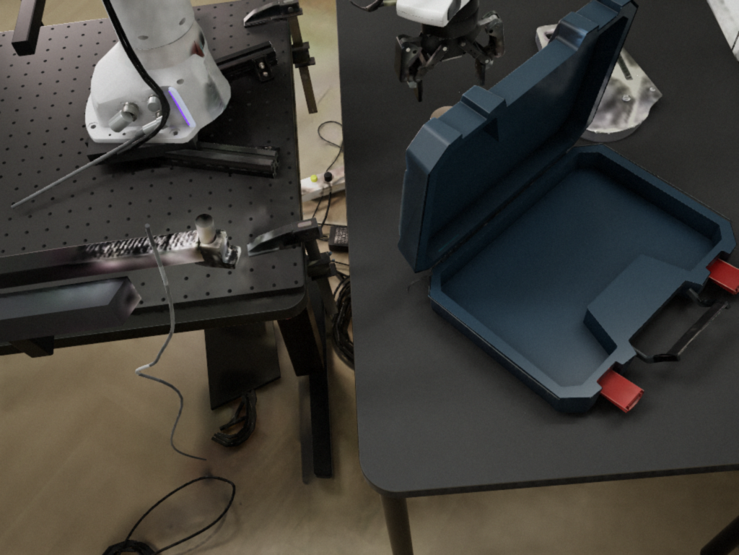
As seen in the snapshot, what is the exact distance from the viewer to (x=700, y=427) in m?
0.937

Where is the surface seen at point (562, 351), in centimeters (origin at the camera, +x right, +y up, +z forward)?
(25.8, -9.9, 99.9)

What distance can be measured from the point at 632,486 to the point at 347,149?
0.982m

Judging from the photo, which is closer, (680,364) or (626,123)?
(680,364)

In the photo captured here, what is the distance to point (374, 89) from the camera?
4.357 feet

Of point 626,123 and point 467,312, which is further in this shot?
point 626,123

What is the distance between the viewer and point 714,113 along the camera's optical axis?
1.231 m

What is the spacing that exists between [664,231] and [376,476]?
55.2cm

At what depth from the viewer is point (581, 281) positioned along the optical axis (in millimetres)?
1058

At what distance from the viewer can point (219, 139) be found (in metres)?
1.167

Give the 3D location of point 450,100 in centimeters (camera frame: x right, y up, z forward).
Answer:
(14.1, 30.7, 129.7)

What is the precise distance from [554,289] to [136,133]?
64.3 centimetres

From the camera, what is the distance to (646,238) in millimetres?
1090

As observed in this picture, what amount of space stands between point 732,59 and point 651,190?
37.8cm

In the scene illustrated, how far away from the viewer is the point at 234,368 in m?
1.860

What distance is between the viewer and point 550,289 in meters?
1.055

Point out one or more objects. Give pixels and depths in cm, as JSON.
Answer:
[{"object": "dark blue tool box", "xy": [551, 308], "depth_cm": 103.7}]

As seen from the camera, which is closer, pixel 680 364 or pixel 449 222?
pixel 680 364
